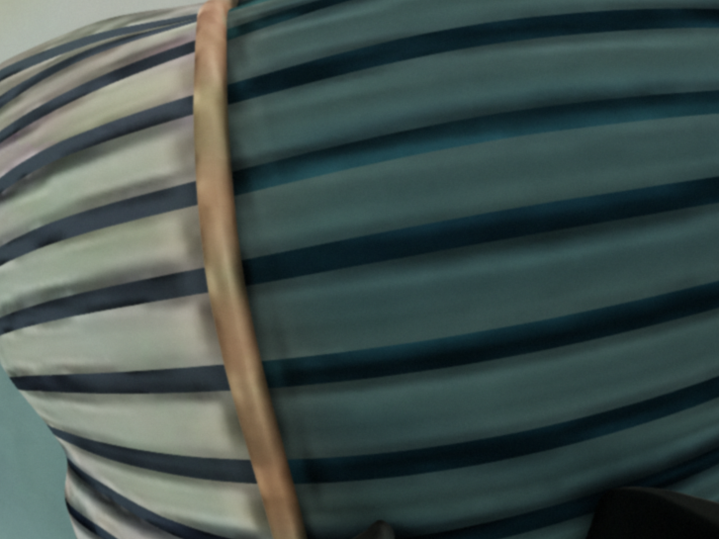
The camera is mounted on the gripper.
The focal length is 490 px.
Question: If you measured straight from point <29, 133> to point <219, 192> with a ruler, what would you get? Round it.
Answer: 0.11 m

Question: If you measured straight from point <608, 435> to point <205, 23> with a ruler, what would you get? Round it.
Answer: 0.17 m

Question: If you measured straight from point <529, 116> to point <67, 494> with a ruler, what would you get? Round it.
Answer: 0.24 m

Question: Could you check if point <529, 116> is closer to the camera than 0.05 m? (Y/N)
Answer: N

